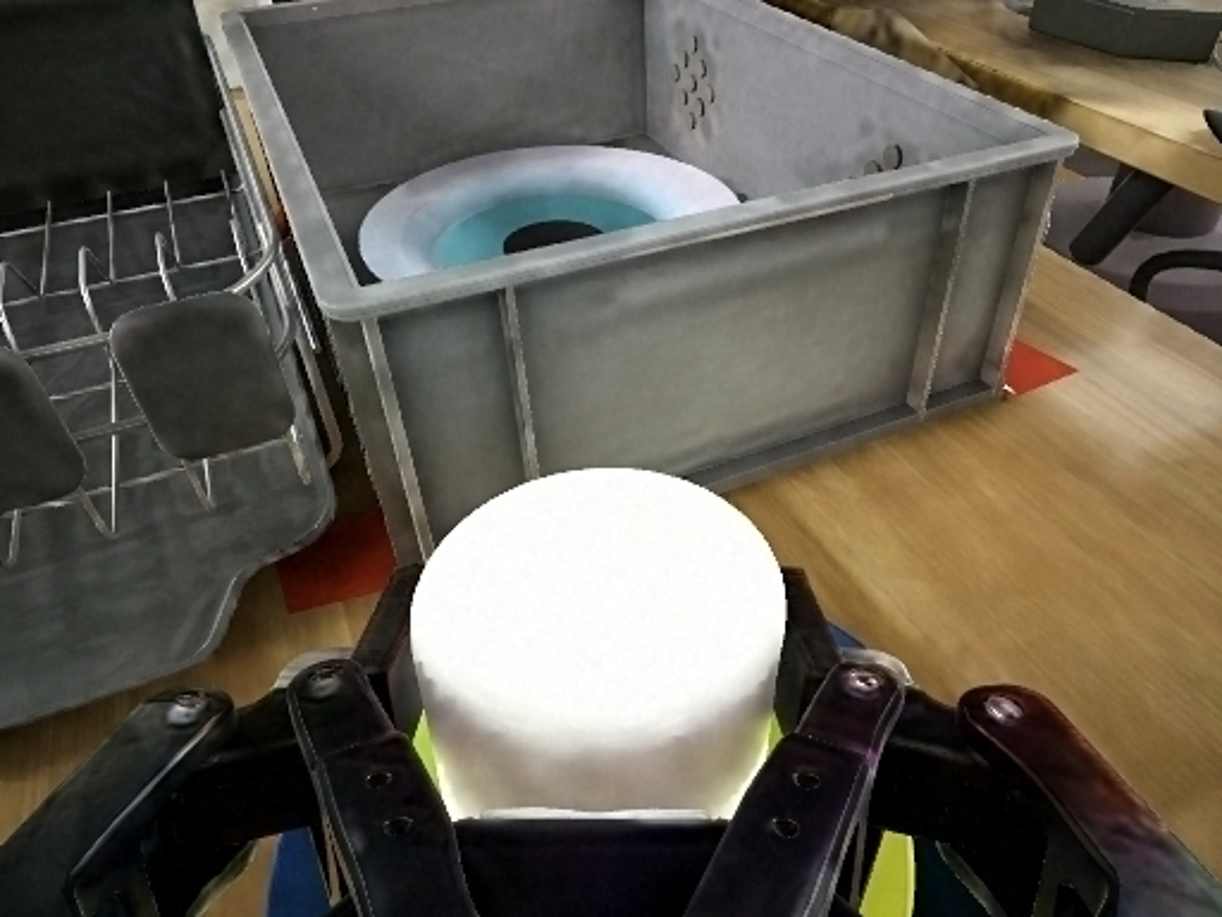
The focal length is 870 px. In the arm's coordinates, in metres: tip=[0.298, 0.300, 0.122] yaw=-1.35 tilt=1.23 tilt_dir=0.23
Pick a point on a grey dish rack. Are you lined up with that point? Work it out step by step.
Grey dish rack: at (211, 366)
Where the gripper would land if lowered vertically: (613, 815)
Error right in the picture ~ -0.114 m
Error up in the picture ~ 0.088 m
Picture right, in the arm's axes = (cos(yaw), sin(yaw)) = (cos(-1.35), sin(-1.35)) = (0.219, -0.976)
Picture up, in the arm's axes = (-sin(yaw), cos(yaw)) = (0.976, 0.219)
Move = error right * picture right + error up * picture up = -0.114 * (0.219, -0.976) + 0.088 * (0.976, 0.219) = (0.061, 0.131) m
Goal = tip + move = (0.298, 0.300) + (0.061, 0.131) = (0.359, 0.431) m
Distance to move = sqrt(0.061**2 + 0.131**2) = 0.145 m
Lined up (within 0.02 m)? 0.145 >= 0.02, so no
